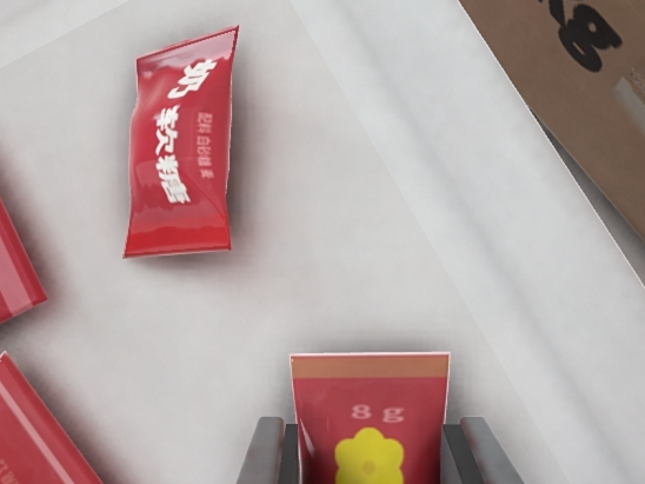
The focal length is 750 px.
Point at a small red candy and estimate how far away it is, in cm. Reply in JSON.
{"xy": [197, 138], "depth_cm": 14.3}
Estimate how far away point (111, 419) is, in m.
0.150
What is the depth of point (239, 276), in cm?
15.5
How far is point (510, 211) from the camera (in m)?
0.147
